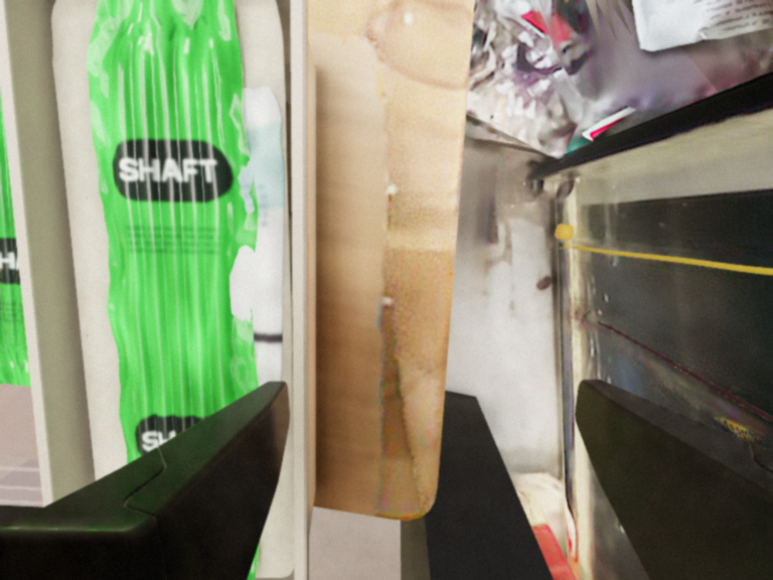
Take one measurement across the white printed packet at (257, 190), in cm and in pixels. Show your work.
Actual size: about 11.2 cm
Opposite edges: (255, 358), (259, 86)
Size in the image = sqrt((259 - 255)^2 + (358 - 86)^2) = 272 px
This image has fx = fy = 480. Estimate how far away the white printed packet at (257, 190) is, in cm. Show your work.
Depth = focal length * actual size / size in the image = 480 * 11.2 / 272 = 19.8 cm
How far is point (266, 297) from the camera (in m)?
0.205
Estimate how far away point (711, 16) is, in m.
0.665
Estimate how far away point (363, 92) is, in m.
0.261
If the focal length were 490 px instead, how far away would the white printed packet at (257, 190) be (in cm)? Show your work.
Depth = focal length * actual size / size in the image = 490 * 11.2 / 272 = 20.2 cm
